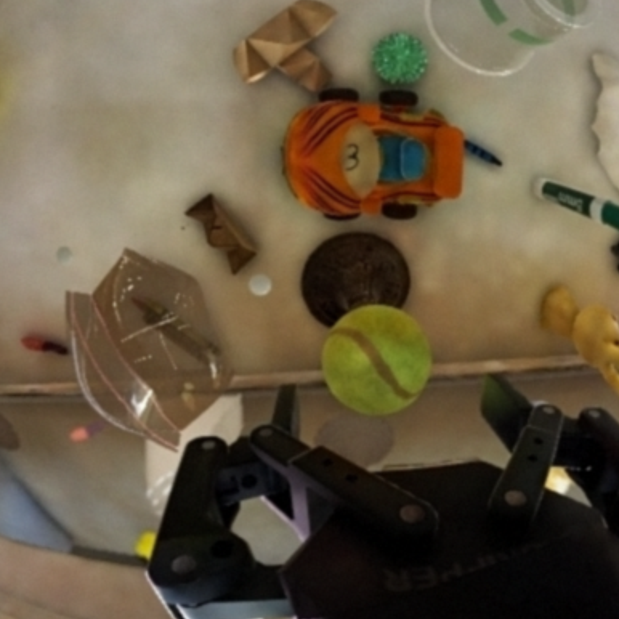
**Question:** Can you tell how far the tan faceted toy at (271, 40) is from the camera? Use a full sentence.
**Answer:** Relative to the camera, the tan faceted toy at (271, 40) sits at a depth of 0.189 meters.

**Question:** Can you tell how far the clear cup at (481, 28) is from the camera? Use a full sentence.
**Answer:** Relative to the camera, the clear cup at (481, 28) sits at a depth of 0.172 meters.

**Question:** Can you tell how far point (172, 36) is from the camera? Use a full sentence.
**Answer:** Relative to the camera, point (172, 36) sits at a depth of 0.217 meters.

**Question:** Can you tell how far the tennis ball at (358, 366) is from the camera? Use a full sentence.
**Answer:** Relative to the camera, the tennis ball at (358, 366) sits at a depth of 0.182 meters.

**Question:** Can you tell how far the orange toy car at (395, 164) is from the camera? Use a full sentence.
**Answer:** Relative to the camera, the orange toy car at (395, 164) sits at a depth of 0.225 meters.

**Question:** Can you tell how far the clear plastic bag at (167, 329) is from the camera? Use a full sentence.
**Answer:** Relative to the camera, the clear plastic bag at (167, 329) sits at a depth of 0.262 meters.

